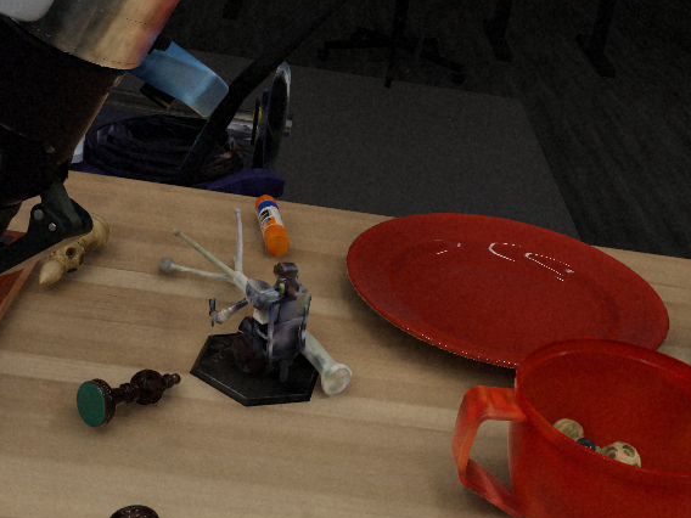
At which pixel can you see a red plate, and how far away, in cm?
(490, 298), 89.7 cm

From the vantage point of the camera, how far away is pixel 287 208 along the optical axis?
100.4 centimetres

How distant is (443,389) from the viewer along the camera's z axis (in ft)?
2.538

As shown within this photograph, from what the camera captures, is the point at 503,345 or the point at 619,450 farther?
the point at 503,345

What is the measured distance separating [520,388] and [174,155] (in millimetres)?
685

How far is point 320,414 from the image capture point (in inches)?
28.55

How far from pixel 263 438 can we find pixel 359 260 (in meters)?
0.230

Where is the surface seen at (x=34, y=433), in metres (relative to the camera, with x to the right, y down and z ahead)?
(-0.184, 0.103, 0.662)

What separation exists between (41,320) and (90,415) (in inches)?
5.01

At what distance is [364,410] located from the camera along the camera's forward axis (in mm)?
736

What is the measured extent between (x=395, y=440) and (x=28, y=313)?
27.4cm

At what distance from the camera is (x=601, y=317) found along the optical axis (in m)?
0.897

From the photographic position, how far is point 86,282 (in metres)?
0.829

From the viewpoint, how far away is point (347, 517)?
2.097 feet

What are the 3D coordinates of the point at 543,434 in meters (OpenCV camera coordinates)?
(0.108, 0.096, 0.612)

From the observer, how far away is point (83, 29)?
1.706 feet

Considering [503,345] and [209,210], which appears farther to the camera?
[209,210]
